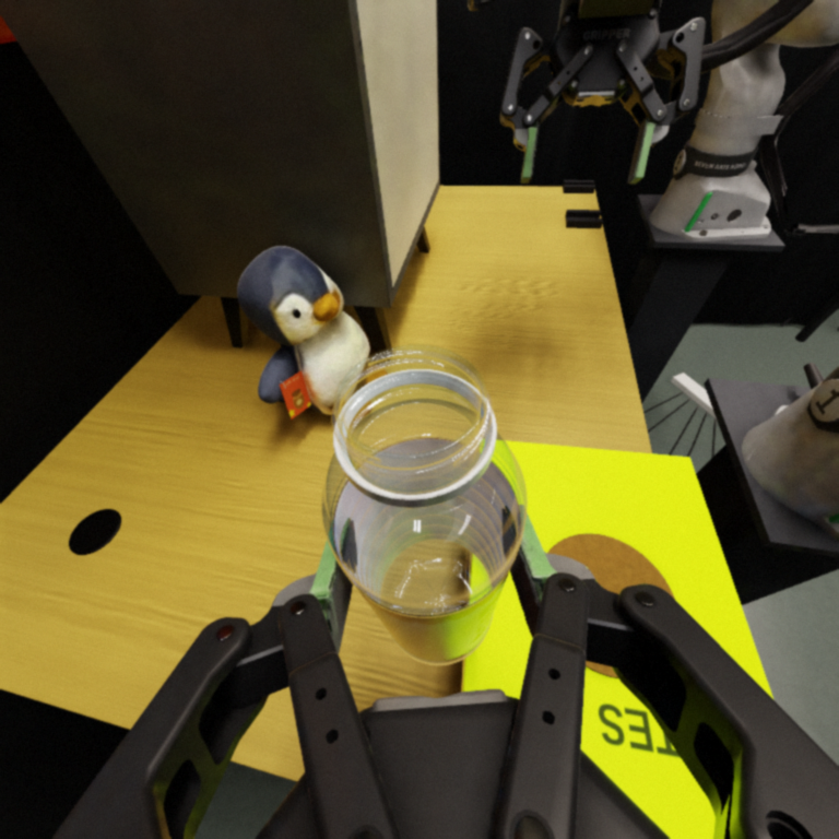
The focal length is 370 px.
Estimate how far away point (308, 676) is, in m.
0.083
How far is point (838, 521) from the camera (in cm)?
37.8
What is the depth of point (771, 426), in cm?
42.5
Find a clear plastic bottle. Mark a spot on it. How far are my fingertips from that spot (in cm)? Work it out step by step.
Where the fingertips would meet: at (428, 527), depth ≈ 15.6 cm
Clear plastic bottle: at (405, 497), depth ≈ 7.9 cm
Forward = object depth - fingertip depth = 7.9 - 15.6 = -7.7 cm
Right of the fingertips ≈ -0.7 cm
Down from the fingertips ≈ -2.9 cm
Distance = sqrt(forward^2 + right^2 + down^2) = sqrt((-7.7)^2 + (-0.7)^2 + (-2.9)^2) = 8.3 cm
